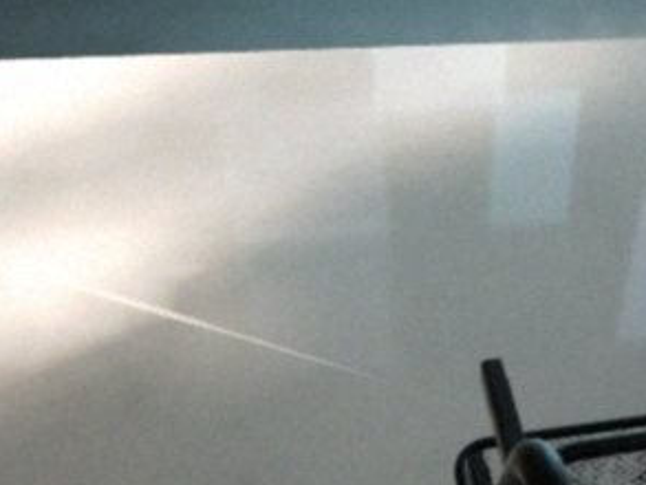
If I'm looking through this camera, how far away is the surface at (142, 234)? Tell me briefly.
Answer:
About 71 cm.
Depth reading at the surface at (340, 139)? Tell me briefly.
Answer:
The surface at (340, 139) sits about 79 cm away.
Which has the lower depth value, the surface at (459, 406) or the surface at (490, 87)? Tell me briefly.
Answer:
It's the surface at (459, 406).
Depth to the surface at (210, 111), please. Tell me briefly.
Answer:
Depth: 83 cm.
